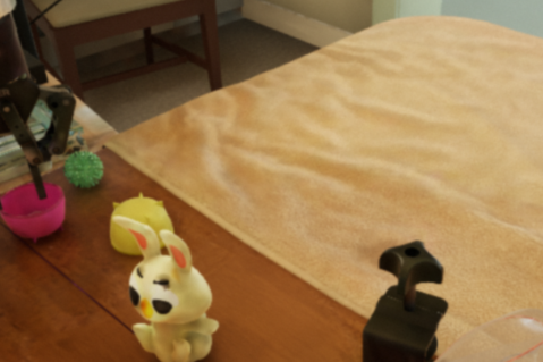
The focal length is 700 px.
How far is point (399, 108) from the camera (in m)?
0.894
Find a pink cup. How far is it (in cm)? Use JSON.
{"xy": [15, 203], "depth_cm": 68.9}
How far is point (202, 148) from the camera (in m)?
0.794
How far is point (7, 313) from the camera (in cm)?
59.6
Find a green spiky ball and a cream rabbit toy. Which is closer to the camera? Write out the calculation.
Green spiky ball: at (83, 165), depth ≈ 73.3 cm
Cream rabbit toy: at (169, 300), depth ≈ 49.3 cm
Compare the depths: 49.3 < 73.3
Answer: cream rabbit toy
